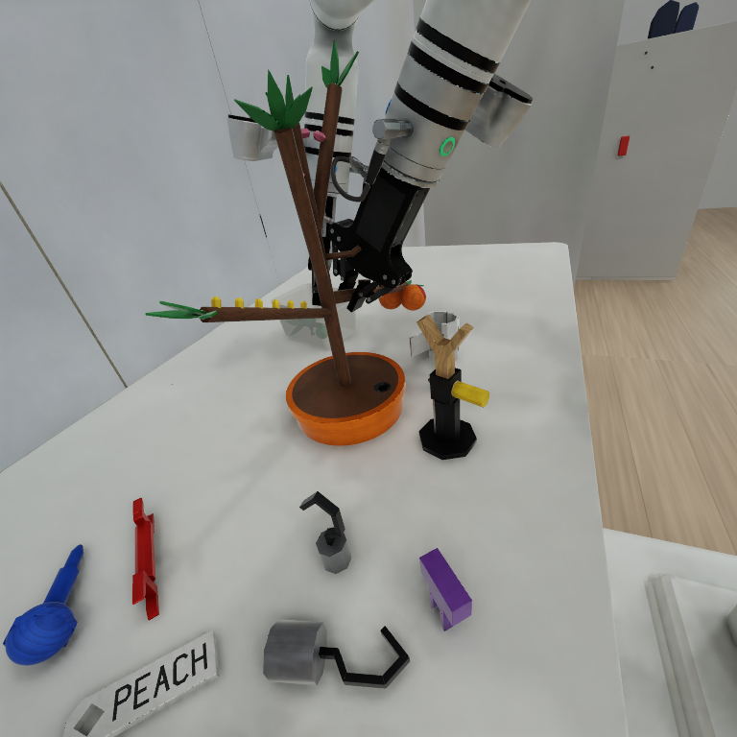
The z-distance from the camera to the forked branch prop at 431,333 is 29.8 centimeters.
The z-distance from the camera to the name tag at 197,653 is 22.7 centimeters.
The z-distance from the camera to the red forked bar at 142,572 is 25.8 centimeters.
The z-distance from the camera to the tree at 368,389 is 38.5 centimeters.
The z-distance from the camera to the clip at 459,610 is 19.5 centimeters.
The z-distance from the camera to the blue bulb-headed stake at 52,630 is 23.2 centimeters.
